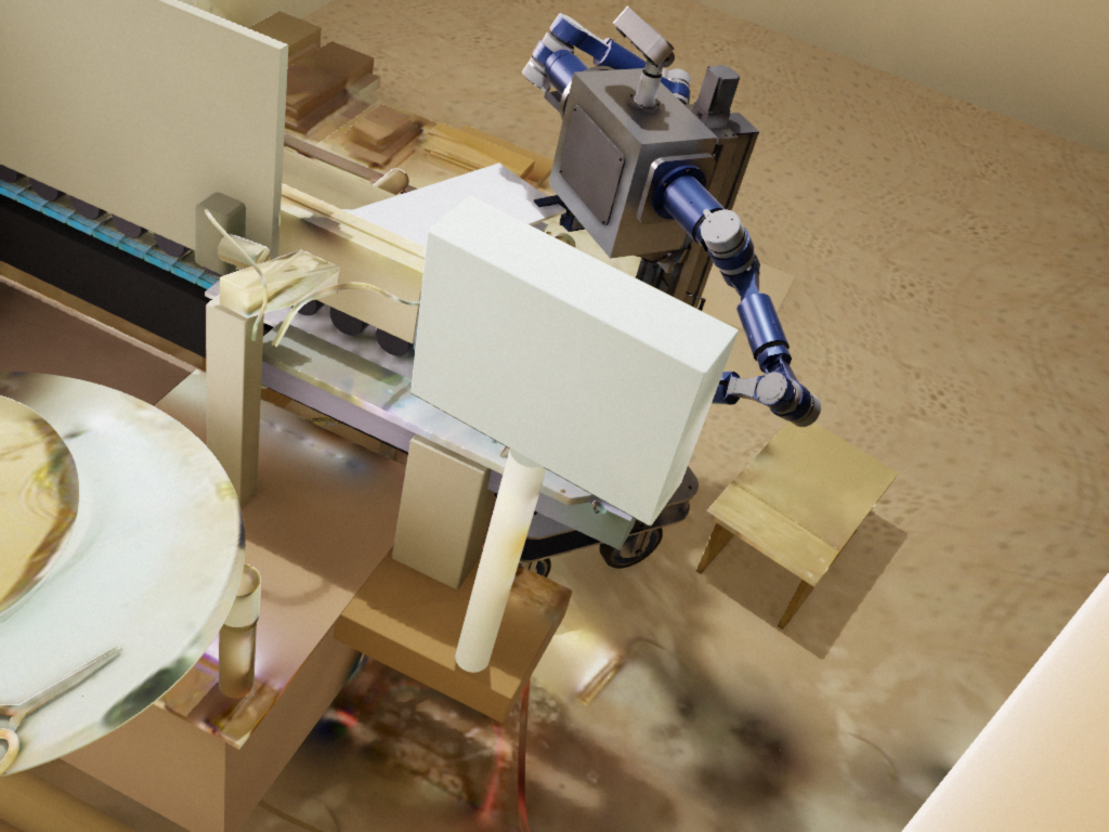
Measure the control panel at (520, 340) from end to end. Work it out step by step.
Real span: about 45.4 cm
Endpoints: (421, 290), (700, 431)
Span in the image = sqrt((700 - 421)^2 + (431 - 290)^2) = 313 px
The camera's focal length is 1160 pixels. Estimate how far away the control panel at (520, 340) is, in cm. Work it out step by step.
Distance = focal length * real span / span in the image = 1160 * 45.4 / 313 = 168.3 cm
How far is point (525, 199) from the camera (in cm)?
279.1
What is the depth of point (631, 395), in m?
1.610
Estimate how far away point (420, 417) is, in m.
2.105
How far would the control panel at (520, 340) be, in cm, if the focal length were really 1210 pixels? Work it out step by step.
Distance = focal length * real span / span in the image = 1210 * 45.4 / 313 = 175.5 cm
